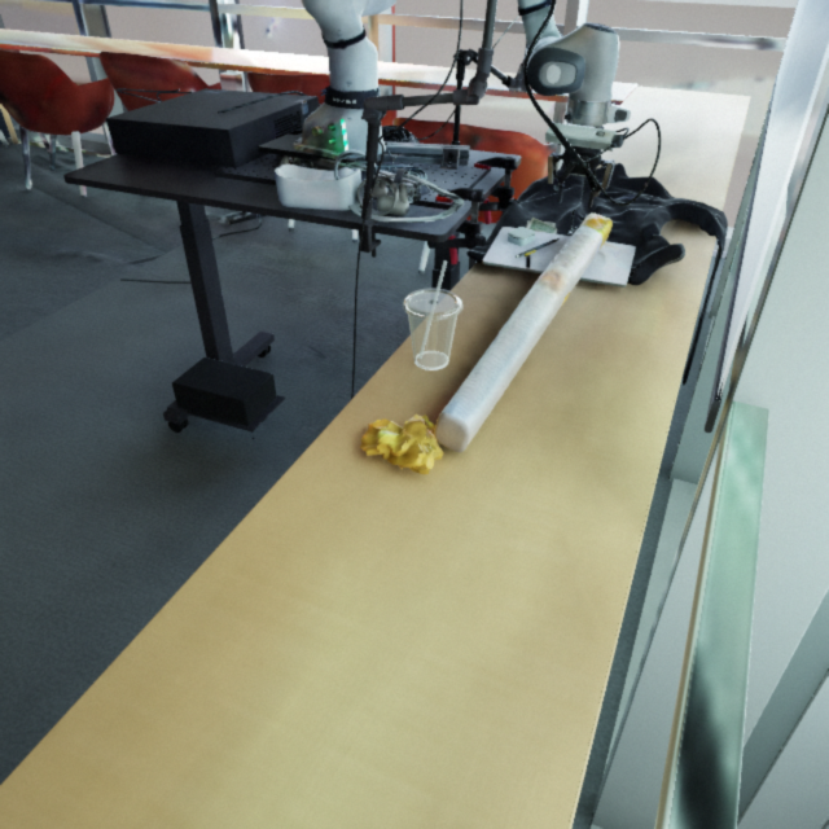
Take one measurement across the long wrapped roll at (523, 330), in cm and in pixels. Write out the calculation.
Real size ≈ 6.3 cm
Edge pixels: (508, 320), (538, 340)
Size in the image = √((538 − 508)² + (340 − 320)²) = 36 px
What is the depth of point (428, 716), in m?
0.66
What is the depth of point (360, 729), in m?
0.65
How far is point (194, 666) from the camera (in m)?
0.70
